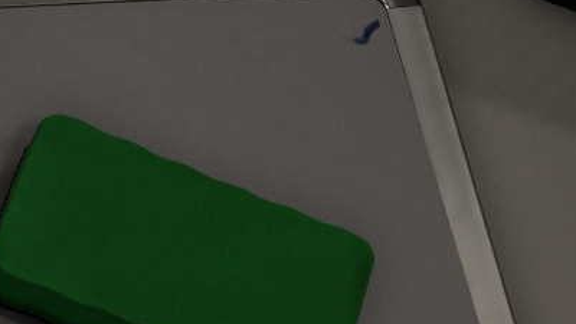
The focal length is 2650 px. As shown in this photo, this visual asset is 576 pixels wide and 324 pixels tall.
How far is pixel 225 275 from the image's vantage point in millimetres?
743

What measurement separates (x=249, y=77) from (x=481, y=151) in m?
0.082

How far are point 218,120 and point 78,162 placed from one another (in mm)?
63

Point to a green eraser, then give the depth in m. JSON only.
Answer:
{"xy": [246, 264], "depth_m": 0.747}

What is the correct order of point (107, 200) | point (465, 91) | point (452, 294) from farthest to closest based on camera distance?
point (465, 91) → point (452, 294) → point (107, 200)

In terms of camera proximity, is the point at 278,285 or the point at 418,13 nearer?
the point at 278,285

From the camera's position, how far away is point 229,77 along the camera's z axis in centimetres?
80.4

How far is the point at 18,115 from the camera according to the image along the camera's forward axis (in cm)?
77.4

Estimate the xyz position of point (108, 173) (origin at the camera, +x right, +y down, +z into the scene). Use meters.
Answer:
(-0.051, 0.003, 0.747)

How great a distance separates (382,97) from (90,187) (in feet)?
0.382

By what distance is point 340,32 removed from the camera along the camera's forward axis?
0.825 metres

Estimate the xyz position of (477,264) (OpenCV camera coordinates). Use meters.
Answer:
(0.057, 0.031, 0.800)

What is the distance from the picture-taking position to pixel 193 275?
0.740m

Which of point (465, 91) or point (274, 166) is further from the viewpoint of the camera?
point (465, 91)

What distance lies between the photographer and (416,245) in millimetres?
796

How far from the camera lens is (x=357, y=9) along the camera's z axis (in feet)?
2.726

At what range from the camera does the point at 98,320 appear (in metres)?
0.732

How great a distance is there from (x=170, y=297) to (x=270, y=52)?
10.9 cm
